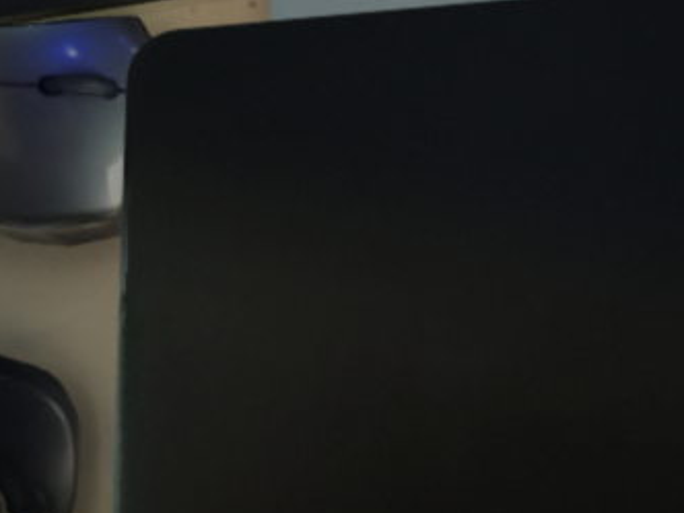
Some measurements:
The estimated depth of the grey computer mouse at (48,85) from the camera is 204 mm.
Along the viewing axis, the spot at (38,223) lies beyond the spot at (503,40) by 94 mm.
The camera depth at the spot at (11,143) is 202 mm.
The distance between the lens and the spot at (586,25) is 111 mm.
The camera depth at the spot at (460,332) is 106 mm.
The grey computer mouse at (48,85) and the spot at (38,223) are 31 mm apart.
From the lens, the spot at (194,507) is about 106 mm away.
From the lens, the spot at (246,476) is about 106 mm away.
